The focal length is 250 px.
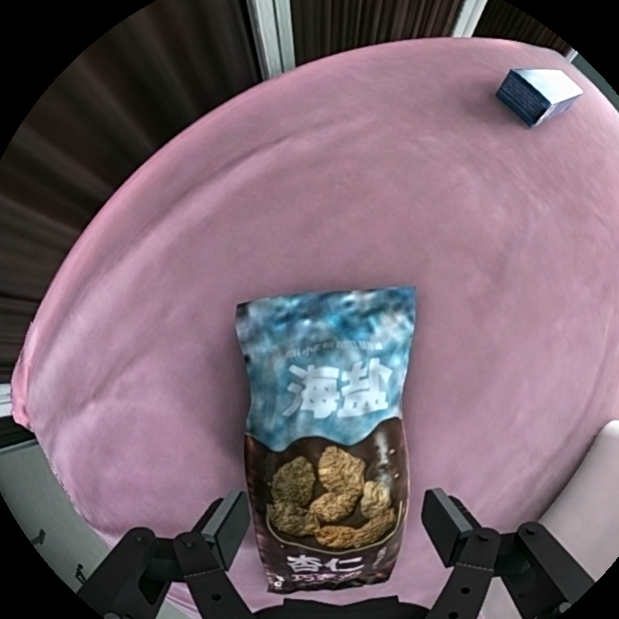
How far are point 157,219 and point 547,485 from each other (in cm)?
36.3

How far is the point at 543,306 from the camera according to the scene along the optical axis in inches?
4.86

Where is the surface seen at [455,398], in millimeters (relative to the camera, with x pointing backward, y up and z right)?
(-122, -50, 83)

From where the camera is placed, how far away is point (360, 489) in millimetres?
93

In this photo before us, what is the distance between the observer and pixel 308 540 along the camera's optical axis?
0.297 feet

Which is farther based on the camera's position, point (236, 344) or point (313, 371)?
point (236, 344)

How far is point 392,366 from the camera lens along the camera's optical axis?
109mm

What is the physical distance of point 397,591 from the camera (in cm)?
10.1

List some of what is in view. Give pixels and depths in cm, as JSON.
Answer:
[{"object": "blue cookie box", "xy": [513, 104], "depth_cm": 13.9}]

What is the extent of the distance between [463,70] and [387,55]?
9.0 centimetres

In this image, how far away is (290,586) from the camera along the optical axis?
0.10 metres

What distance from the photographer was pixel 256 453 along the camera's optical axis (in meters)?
0.11

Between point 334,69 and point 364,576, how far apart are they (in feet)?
1.34

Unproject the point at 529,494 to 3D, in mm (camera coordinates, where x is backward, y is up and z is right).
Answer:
(-104, -141, 168)

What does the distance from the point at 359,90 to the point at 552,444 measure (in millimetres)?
324

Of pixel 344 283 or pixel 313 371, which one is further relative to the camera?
pixel 344 283

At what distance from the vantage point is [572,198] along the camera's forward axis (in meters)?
0.13

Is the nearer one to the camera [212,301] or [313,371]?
[313,371]
